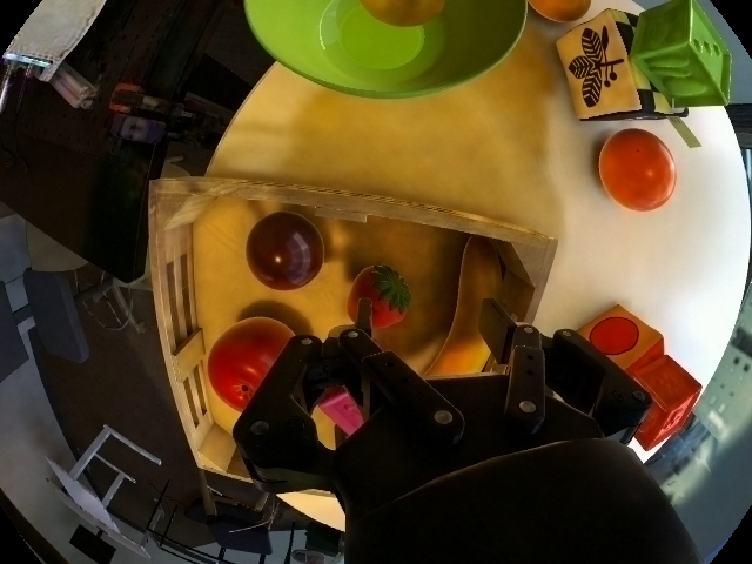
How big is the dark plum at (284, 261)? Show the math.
True span ≈ 5.1 cm
Edges: (284, 211), (284, 290)
Span in the image = 290 − 211 = 79 px
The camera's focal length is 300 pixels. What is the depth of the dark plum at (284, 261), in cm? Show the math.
Depth = focal length × true span ÷ span in the image = 300 × 5.1 ÷ 79 = 19.4 cm
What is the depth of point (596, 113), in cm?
16.3
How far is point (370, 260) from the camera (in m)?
0.228
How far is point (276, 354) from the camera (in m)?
0.190
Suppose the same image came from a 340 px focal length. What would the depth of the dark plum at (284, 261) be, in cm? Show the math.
Depth = focal length × true span ÷ span in the image = 340 × 5.1 ÷ 79 = 21.9 cm
